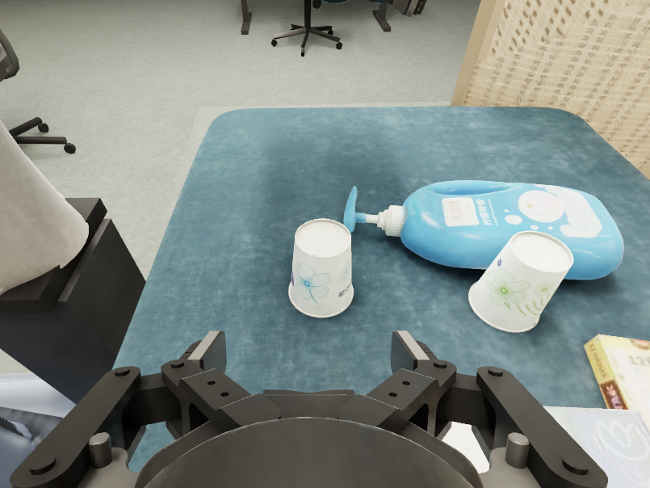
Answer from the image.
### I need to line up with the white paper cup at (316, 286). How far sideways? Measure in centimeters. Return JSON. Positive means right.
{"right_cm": 0.7}

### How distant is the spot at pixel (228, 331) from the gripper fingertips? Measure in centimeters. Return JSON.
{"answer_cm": 19.0}

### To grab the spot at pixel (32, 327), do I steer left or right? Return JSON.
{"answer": "left"}

